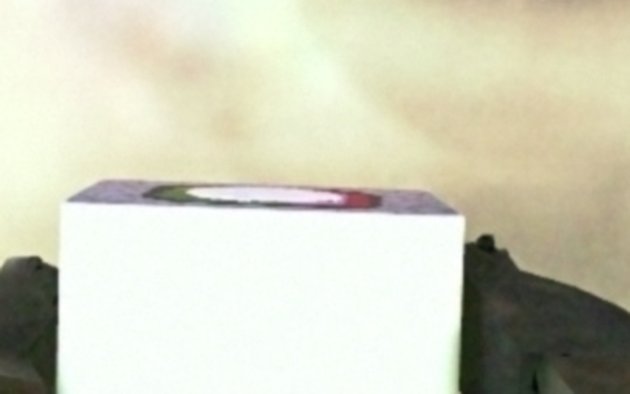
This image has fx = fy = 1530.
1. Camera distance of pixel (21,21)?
About 7.8 inches.
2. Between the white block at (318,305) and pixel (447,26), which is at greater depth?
Pixel (447,26).
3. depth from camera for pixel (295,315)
About 5.4 inches.
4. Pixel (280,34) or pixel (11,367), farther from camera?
Pixel (280,34).
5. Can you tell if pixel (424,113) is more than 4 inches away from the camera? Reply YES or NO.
YES.
